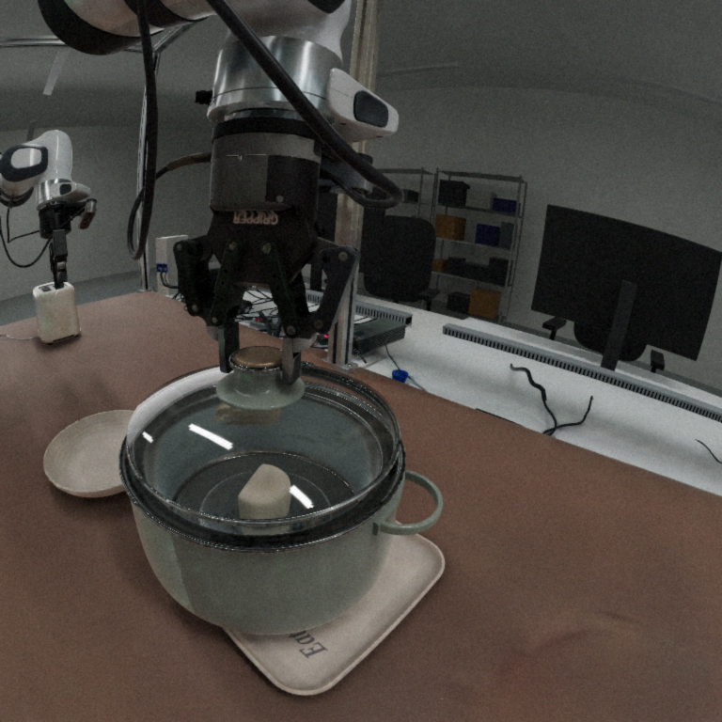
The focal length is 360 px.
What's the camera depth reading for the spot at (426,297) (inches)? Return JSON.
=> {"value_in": 74.2}
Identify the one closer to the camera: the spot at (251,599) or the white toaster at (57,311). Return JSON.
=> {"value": "spot at (251,599)"}
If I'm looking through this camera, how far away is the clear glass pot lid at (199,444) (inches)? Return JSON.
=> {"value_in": 8.2}
